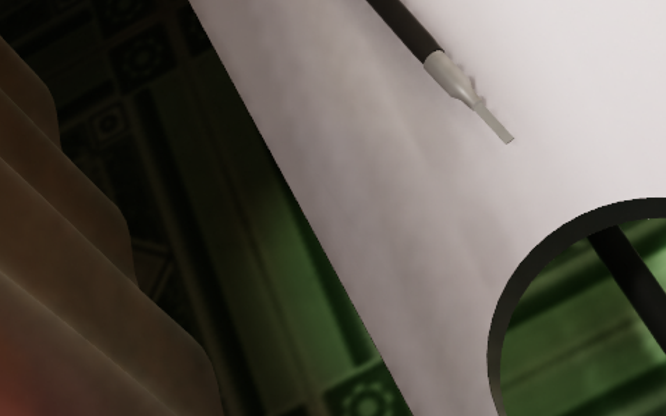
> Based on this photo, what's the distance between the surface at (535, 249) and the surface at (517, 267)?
7 mm
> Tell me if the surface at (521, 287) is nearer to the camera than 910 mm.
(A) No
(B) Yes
B
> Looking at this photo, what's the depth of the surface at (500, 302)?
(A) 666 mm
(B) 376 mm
B
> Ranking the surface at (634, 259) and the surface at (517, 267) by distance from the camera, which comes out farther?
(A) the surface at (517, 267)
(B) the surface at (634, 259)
B
